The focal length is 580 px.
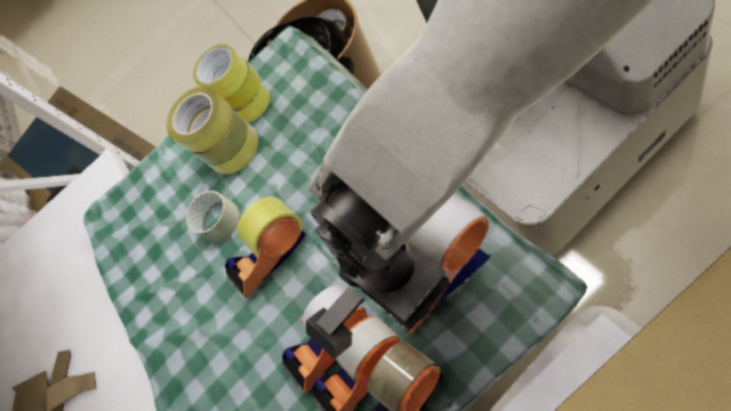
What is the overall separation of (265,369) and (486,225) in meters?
0.46

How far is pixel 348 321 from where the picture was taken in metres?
0.88

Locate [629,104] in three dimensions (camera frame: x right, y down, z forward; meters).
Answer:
(0.466, -0.178, 1.028)

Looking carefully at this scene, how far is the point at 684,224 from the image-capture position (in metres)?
1.18

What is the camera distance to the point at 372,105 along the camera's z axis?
1.282 feet

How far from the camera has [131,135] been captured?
1791 millimetres

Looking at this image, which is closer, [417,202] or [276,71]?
[417,202]

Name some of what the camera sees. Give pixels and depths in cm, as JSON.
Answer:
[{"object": "tape dispenser", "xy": [455, 264], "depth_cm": 67.7}, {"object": "thick tape roll", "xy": [179, 130], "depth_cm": 105.5}, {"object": "white empty core", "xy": [233, 216], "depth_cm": 104.7}]

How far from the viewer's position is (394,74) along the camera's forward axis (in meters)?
0.38

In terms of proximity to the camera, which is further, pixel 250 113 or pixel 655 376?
pixel 250 113

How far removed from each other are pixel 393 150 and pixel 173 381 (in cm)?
74.9

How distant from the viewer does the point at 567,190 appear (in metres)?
1.05

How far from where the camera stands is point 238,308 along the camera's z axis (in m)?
0.99

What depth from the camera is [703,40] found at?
3.316 feet

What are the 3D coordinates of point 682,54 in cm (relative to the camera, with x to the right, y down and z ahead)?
(53.8, -25.7, 99.0)

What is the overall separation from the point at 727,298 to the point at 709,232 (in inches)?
34.67

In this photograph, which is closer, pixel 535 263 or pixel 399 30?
pixel 535 263

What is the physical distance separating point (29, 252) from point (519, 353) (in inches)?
45.38
